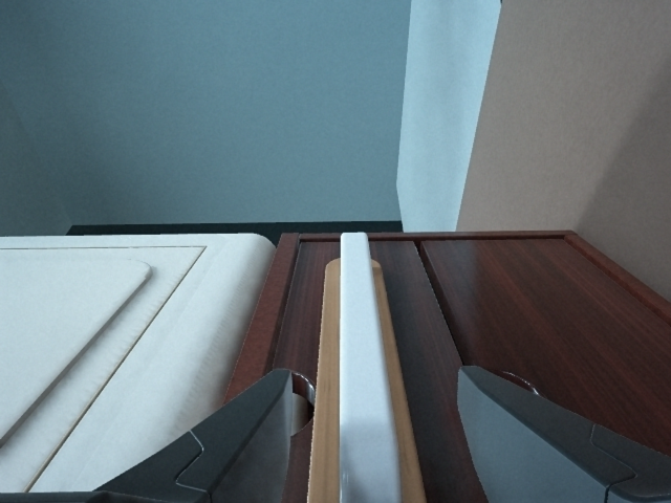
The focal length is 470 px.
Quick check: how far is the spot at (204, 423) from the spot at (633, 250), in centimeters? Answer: The estimated distance from the spot at (633, 250) to the spot at (204, 423) is 26.8 cm.
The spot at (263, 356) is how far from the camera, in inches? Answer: Measured from the camera, the spot at (263, 356) is 7.7 in away.
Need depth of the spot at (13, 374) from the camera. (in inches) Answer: Along the camera's viewing axis, the spot at (13, 374) is 6.7 in out.
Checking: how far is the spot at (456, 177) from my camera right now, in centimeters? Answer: In this image, the depth of the spot at (456, 177) is roughly 72.9 cm.
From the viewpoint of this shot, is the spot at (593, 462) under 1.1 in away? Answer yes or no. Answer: no
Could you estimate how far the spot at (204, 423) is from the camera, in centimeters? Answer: The distance from the camera to the spot at (204, 423) is 7.7 cm.
